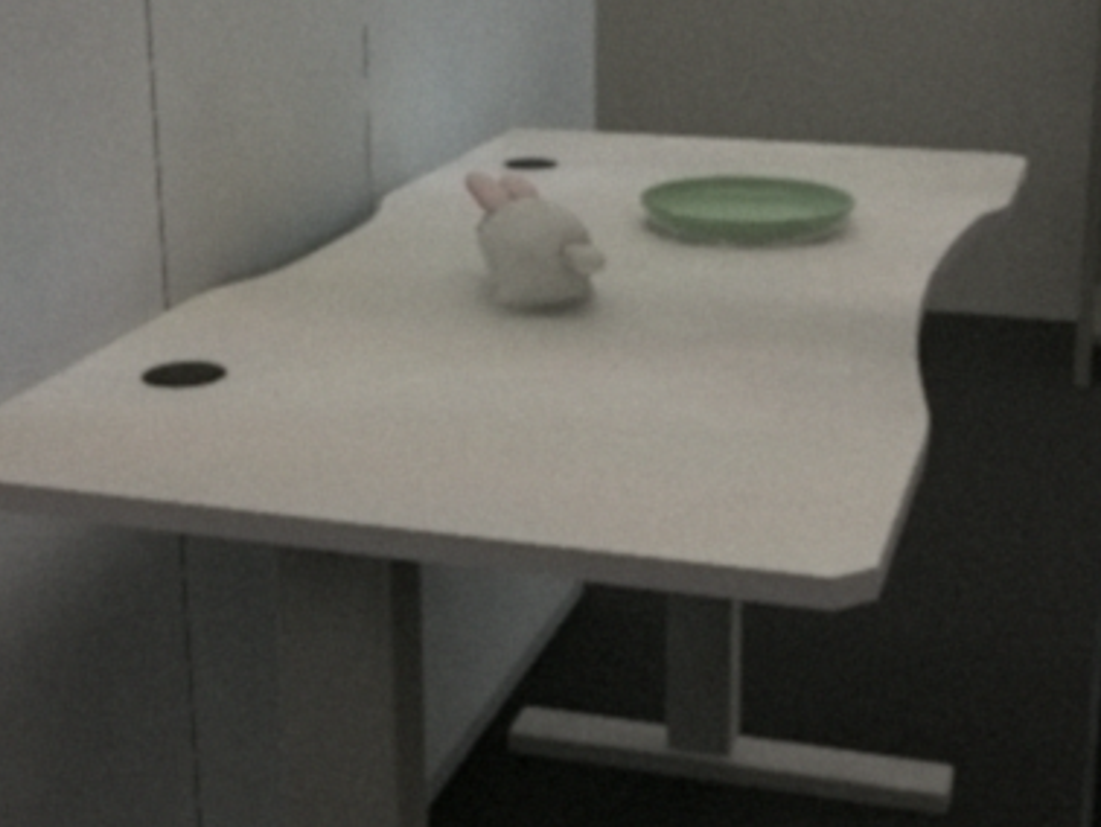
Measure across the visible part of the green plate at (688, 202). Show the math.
True size ≈ 19.1 cm
Edges: (643, 208), (852, 208)
Size in the image = 852 - 643 = 209 px
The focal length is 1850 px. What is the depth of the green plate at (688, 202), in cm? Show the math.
Depth = focal length × true size / size in the image = 1850 × 19.1 / 209 = 169.1 cm
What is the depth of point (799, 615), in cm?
267.5
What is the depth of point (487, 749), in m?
2.301
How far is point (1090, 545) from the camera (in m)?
2.925
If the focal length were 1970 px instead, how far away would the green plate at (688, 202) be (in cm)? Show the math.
Depth = focal length × true size / size in the image = 1970 × 19.1 / 209 = 180.0 cm
